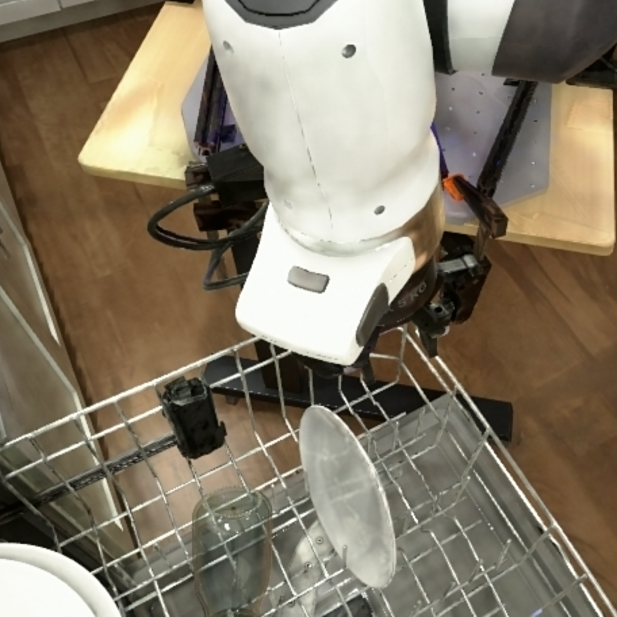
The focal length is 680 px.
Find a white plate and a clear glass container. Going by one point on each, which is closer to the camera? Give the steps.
White plate: pixel (341, 458), depth ≈ 73.0 cm
Clear glass container: pixel (226, 548), depth ≈ 63.4 cm
Comparison: 63.4 < 73.0
Closer to the camera: clear glass container
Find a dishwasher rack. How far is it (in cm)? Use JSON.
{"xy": [188, 416], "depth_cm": 75.8}
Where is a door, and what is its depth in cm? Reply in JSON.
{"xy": [34, 395], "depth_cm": 99.0}
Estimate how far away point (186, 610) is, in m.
1.120
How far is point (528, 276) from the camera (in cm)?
176.2
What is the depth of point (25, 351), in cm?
106.0
